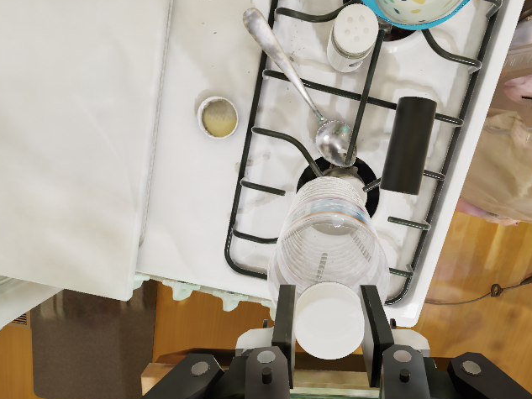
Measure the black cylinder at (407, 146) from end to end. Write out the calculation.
Physical size ≈ 9.0 cm
Opposite edges: (398, 192), (418, 96)
Size in the image = √((418 - 398)² + (192 - 96)²) = 98 px
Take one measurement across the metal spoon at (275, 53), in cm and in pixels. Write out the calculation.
Physical size ≈ 12.7 cm
Opposite edges: (246, 10), (322, 123)
Size in the image = √((322 - 246)² + (123 - 10)²) = 136 px
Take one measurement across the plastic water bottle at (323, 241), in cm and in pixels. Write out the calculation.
Physical size ≈ 5.1 cm
Opposite edges: (276, 243), (379, 240)
Size in the image = √((379 - 276)² + (243 - 240)²) = 103 px
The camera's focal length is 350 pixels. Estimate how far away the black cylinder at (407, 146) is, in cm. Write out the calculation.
Distance from the camera = focal length · physical size / size in the image = 350 · 9.0 / 98 = 32.1 cm
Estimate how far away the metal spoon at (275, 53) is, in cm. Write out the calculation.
Distance from the camera = focal length · physical size / size in the image = 350 · 12.7 / 136 = 32.7 cm
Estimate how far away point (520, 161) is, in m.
0.517
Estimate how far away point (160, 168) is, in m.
0.403
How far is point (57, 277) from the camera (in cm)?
41.8
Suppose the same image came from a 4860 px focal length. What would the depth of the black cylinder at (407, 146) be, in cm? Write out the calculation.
Distance from the camera = focal length · physical size / size in the image = 4860 · 9.0 / 98 = 446.3 cm
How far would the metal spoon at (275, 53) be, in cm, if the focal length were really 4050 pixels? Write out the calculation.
Distance from the camera = focal length · physical size / size in the image = 4050 · 12.7 / 136 = 378.2 cm
